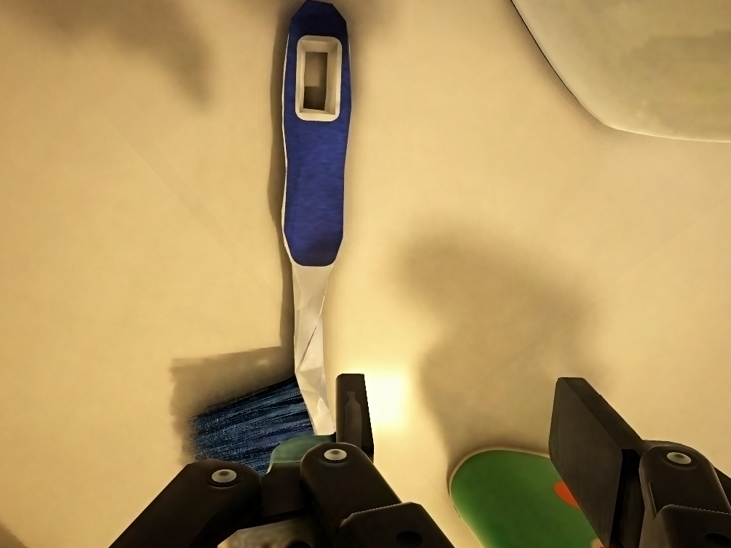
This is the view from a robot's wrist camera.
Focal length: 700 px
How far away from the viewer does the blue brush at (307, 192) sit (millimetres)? 270 mm
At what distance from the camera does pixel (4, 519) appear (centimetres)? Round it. 30 cm
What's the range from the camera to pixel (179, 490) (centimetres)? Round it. 11 cm
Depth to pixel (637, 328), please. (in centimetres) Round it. 33 cm
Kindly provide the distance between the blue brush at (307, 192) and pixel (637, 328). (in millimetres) 173 mm
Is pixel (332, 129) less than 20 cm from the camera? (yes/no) no
